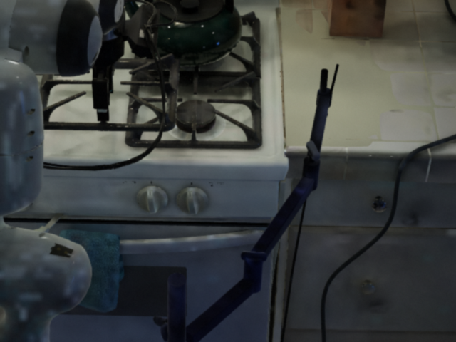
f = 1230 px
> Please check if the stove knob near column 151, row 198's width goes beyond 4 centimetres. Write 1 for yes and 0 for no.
1
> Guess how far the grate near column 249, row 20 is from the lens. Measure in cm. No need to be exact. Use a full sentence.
The camera sees the grate near column 249, row 20 at a depth of 264 centimetres.
